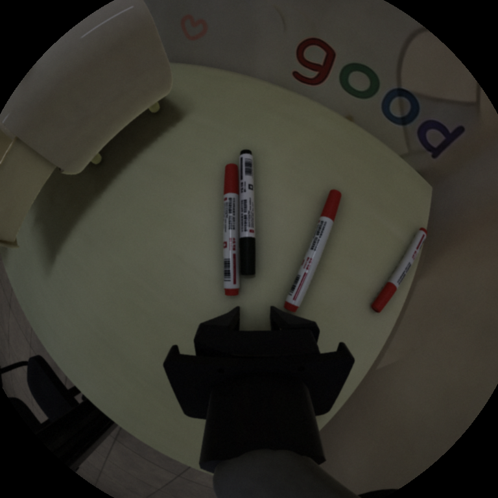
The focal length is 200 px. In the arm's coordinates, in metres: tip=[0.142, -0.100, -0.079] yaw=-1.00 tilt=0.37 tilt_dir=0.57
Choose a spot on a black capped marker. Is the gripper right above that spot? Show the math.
Black capped marker: at (248, 215)
Going straight down, the gripper lands at: (254, 310)
Error right in the picture ≈ -0.006 m
Error up in the picture ≈ 0.096 m
Picture right, in the arm's axes = (cos(yaw), sin(yaw)) = (cos(-1.00), sin(-1.00)) = (0.540, -0.841)
Picture up, in the arm's axes = (-sin(yaw), cos(yaw)) = (0.841, 0.540)
Move = error right × picture right + error up × picture up = -0.006 × (0.540, -0.841) + 0.096 × (0.841, 0.540) = (0.077, 0.057) m
Target = tip + move = (0.142, -0.100) + (0.077, 0.057) = (0.219, -0.043) m
Length of the move = √(0.077² + 0.057²) = 0.096 m
Lined up (within 0.02 m)? 0.096 ≥ 0.02, so no
